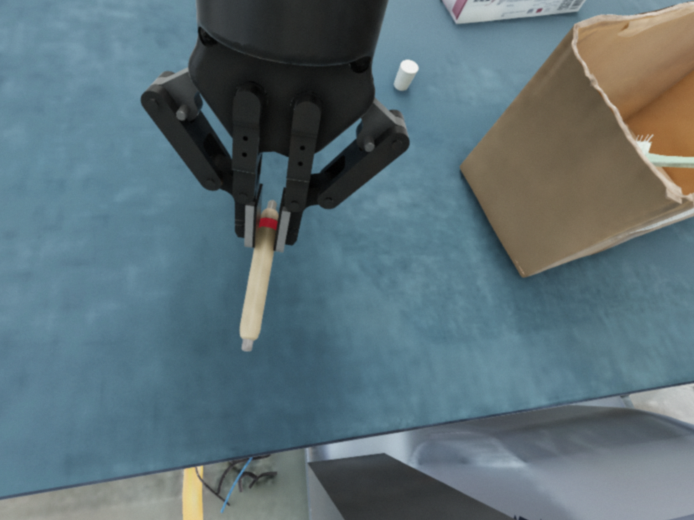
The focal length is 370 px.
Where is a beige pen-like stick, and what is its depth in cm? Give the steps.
Pixel: (263, 237)
Edges: (246, 351), (272, 199)
Span in pixels = √((272 - 246)² + (351 - 199)²) = 154 px
True span ≈ 9.8 cm
Depth = focal length · true span / span in pixels = 370 · 9.8 / 154 = 23.5 cm
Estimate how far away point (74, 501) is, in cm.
84.3
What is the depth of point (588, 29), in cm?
25.0
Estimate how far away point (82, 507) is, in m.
0.840
